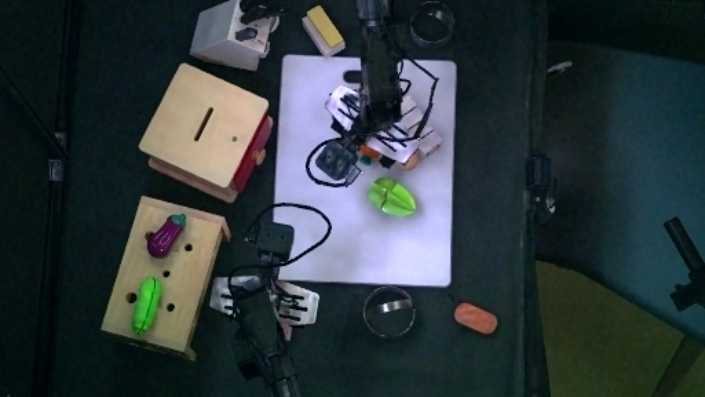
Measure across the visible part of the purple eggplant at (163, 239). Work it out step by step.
Actual size ≈ 7.5 cm
Endpoints: (152, 256), (181, 213)
Apparent size = √((181 − 152)² + (256 − 213)²) = 52 px
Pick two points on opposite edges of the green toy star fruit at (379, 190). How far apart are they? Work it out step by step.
Actual size ≈ 4.7 cm
Endpoints: (372, 203), (387, 177)
Apparent size = √((387 − 372)² + (203 − 177)²) = 30 px
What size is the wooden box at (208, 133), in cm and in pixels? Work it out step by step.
Actual size ≈ 17.5 cm
Endpoints: (157, 110), (262, 158)
Apparent size = √((262 − 157)² + (158 − 110)²) = 115 px
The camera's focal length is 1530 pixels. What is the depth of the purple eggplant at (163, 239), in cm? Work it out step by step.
Depth = focal length × actual size ÷ apparent size = 1530 × 7.5 ÷ 52 = 220.7 cm
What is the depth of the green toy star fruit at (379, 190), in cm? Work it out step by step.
Depth = focal length × actual size ÷ apparent size = 1530 × 4.7 ÷ 30 = 239.7 cm
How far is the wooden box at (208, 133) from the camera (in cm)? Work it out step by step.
Depth = focal length × actual size ÷ apparent size = 1530 × 17.5 ÷ 115 = 232.8 cm
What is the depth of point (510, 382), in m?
2.31
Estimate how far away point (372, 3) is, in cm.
209.4
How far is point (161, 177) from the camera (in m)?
2.39
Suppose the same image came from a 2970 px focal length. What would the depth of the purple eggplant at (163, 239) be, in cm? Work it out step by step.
Depth = focal length × actual size ÷ apparent size = 2970 × 7.5 ÷ 52 = 428.4 cm
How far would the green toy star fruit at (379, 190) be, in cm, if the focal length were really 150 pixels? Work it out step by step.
Depth = focal length × actual size ÷ apparent size = 150 × 4.7 ÷ 30 = 23.5 cm
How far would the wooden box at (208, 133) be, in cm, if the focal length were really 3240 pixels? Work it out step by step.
Depth = focal length × actual size ÷ apparent size = 3240 × 17.5 ÷ 115 = 493.0 cm
